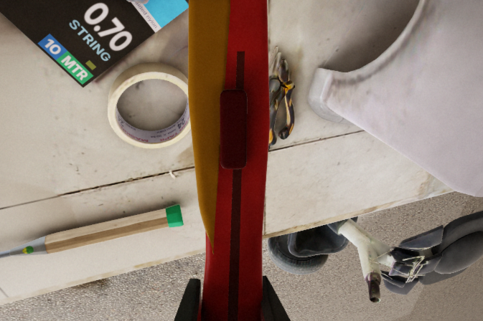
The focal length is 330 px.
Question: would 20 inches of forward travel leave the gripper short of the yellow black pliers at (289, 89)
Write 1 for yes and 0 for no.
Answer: 0

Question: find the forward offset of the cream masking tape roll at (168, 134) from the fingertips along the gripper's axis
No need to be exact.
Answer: 9 inches.

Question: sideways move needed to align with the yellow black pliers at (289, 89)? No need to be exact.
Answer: Right: 3 inches.

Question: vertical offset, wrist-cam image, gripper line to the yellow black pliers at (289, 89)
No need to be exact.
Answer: Up: 3 inches.

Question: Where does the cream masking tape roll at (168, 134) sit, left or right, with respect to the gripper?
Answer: Left.

